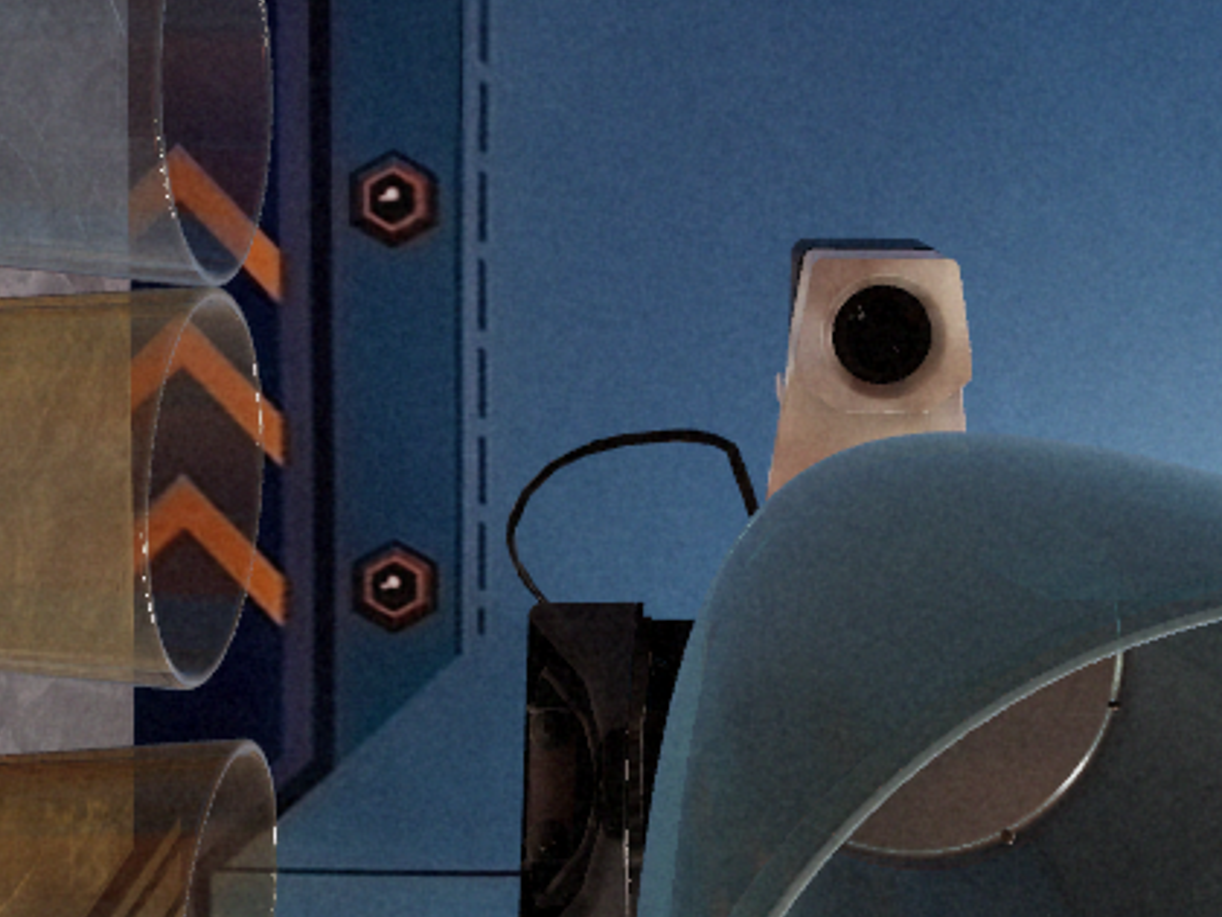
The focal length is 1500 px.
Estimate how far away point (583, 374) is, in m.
0.75
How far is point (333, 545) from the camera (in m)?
0.75
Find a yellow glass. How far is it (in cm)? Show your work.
Location: (13, 531)
Edge pixels: (11, 297), (11, 675)
Span in pixels = 675 - 297 = 378 px
Real span ≈ 7.5 cm
Depth = focal length × real span / span in pixels = 1500 × 7.5 / 378 = 29.8 cm
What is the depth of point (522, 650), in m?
0.76
